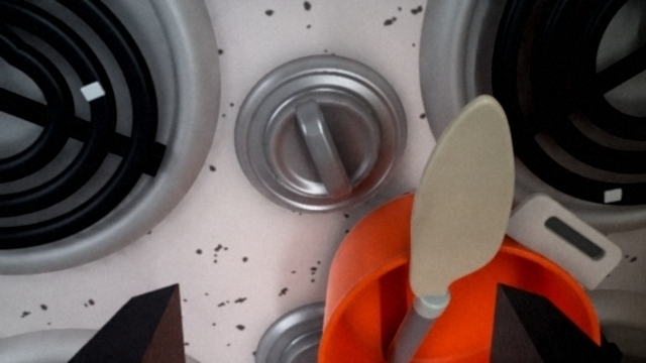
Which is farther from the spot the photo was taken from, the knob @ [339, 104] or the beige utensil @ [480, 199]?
The knob
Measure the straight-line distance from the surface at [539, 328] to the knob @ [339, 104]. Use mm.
114mm
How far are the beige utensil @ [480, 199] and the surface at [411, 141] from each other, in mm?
69mm
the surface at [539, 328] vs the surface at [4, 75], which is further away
The surface at [4, 75]
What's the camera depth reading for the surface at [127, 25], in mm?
193mm
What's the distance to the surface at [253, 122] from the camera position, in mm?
210mm
